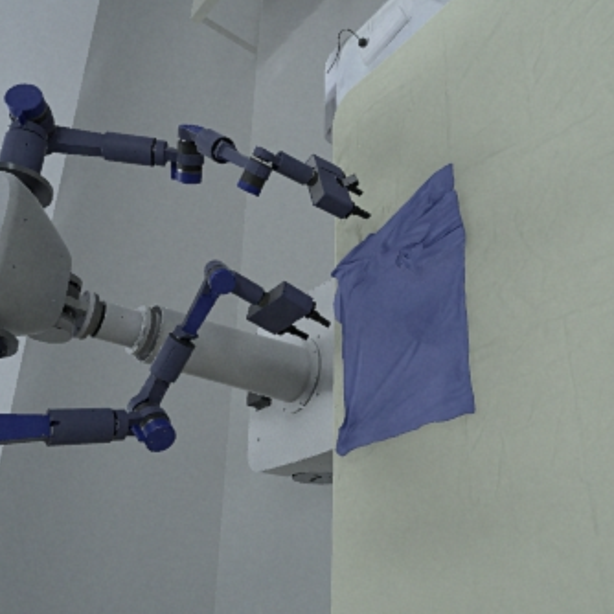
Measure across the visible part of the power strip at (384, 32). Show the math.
True size: about 20.5 cm
Edge pixels: (361, 58), (404, 12)
Size in the image = sqrt((404 - 361)^2 + (58 - 12)^2) = 63 px
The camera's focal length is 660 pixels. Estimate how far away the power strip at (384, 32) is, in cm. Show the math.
Distance = focal length * true size / size in the image = 660 * 20.5 / 63 = 214.8 cm
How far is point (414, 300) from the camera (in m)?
1.513
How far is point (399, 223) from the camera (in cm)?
163.4
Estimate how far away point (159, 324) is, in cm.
176.1
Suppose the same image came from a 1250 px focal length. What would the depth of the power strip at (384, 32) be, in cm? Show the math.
Distance = focal length * true size / size in the image = 1250 * 20.5 / 63 = 406.7 cm
